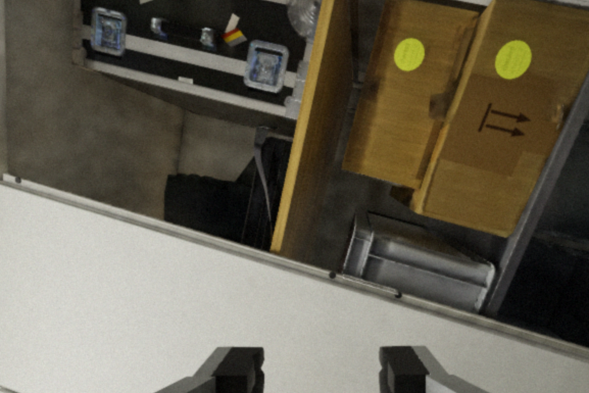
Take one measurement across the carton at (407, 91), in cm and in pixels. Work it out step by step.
True size ≈ 19.0 cm
Edges: (364, 80), (450, 102)
Size in the image = sqrt((450 - 364)^2 + (102 - 80)^2) = 89 px
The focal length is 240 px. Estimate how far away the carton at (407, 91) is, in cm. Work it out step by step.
Distance = focal length * true size / size in the image = 240 * 19.0 / 89 = 51.2 cm
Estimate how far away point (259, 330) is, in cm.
55.6
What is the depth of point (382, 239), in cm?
53.6
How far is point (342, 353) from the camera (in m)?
0.54
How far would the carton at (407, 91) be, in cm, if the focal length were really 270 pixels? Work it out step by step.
Distance = focal length * true size / size in the image = 270 * 19.0 / 89 = 57.6 cm
